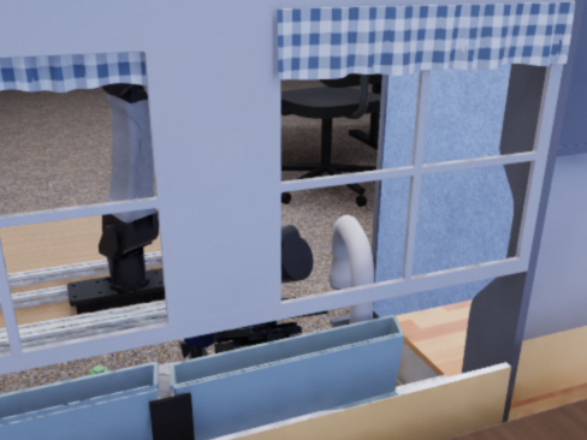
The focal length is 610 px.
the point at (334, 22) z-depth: 47.6 centimetres
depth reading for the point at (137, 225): 96.6 centimetres
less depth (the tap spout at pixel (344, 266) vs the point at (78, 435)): the point at (78, 435)
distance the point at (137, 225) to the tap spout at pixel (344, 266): 36.7 centimetres
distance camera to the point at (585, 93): 61.1 centimetres
